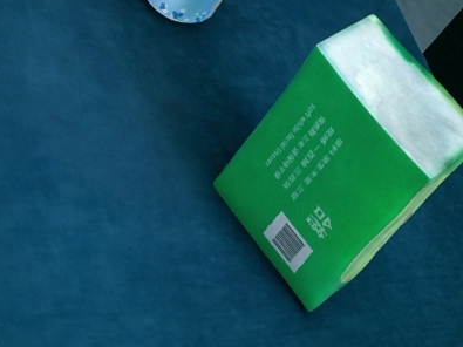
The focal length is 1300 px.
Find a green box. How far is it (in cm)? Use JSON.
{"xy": [383, 154], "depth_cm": 67.5}
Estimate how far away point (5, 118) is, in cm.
74.1
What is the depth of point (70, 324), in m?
0.68
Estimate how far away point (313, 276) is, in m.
0.74
